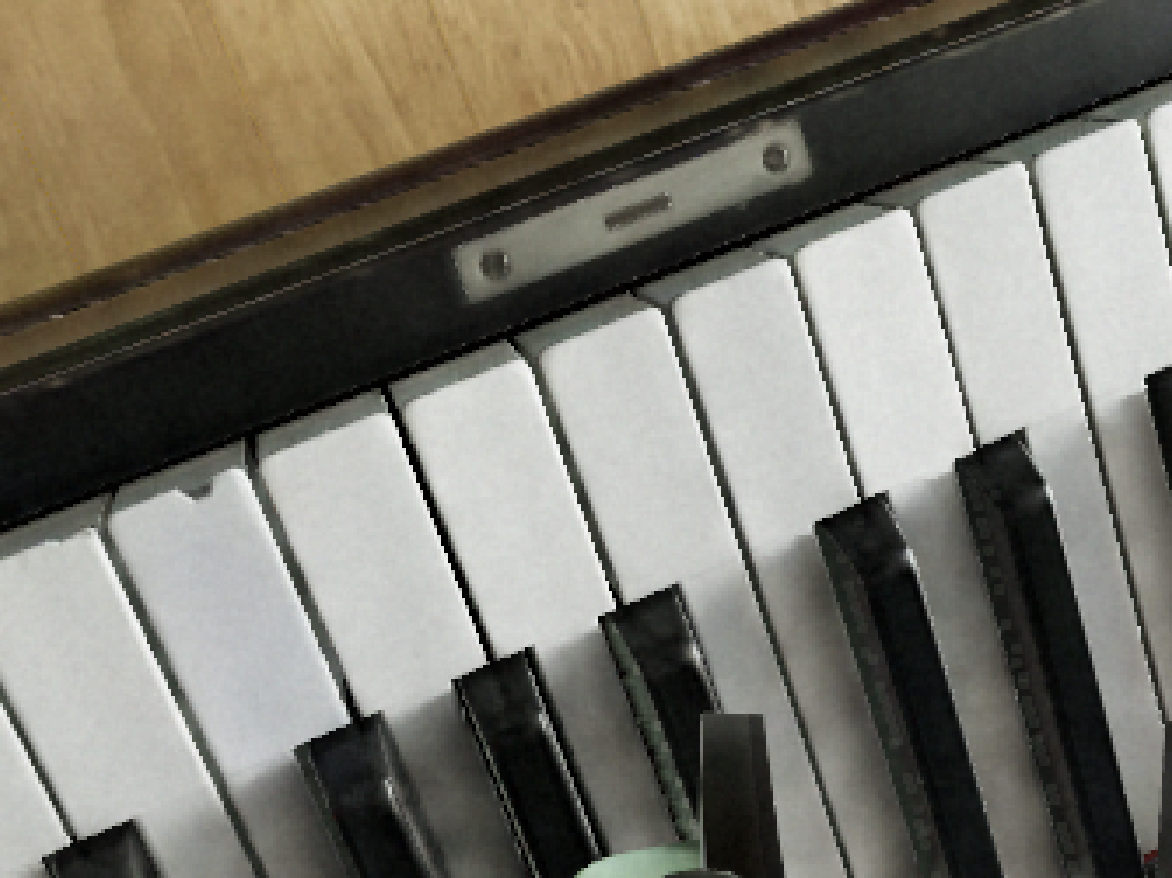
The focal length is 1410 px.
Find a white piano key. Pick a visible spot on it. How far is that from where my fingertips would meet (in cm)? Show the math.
Where the fingertips would meet: pixel (954, 798), depth: about 16.0 cm
White piano key: pixel (358, 561), depth: about 23.0 cm
Forward = object depth - fingertip depth = 23.0 - 16.0 = 7.0 cm
Right of the fingertips: about -8.2 cm
Down from the fingertips: about -1.5 cm
Distance = sqrt(forward^2 + right^2 + down^2) = sqrt(7.0^2 + (-8.2)^2 + (-1.5)^2) = 10.9 cm
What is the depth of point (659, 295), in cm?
24.8
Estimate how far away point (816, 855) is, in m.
0.264
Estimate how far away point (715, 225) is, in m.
0.258
